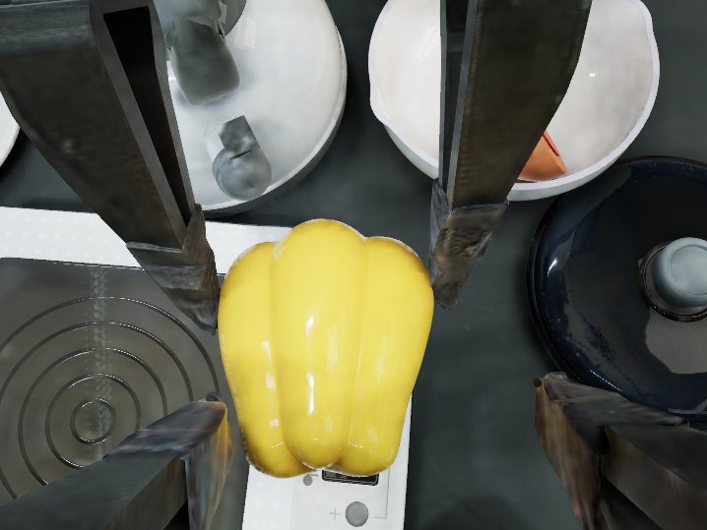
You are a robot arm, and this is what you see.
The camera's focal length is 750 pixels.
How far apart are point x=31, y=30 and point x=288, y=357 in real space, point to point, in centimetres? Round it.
around 8 centimetres
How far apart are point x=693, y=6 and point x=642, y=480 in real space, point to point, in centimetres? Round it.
around 31 centimetres
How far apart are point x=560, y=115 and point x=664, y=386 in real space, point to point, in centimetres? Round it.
around 12 centimetres
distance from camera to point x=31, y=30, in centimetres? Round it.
around 13 centimetres
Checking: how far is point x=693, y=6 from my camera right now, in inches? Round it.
around 14 inches
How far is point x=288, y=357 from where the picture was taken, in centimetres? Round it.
around 15 centimetres
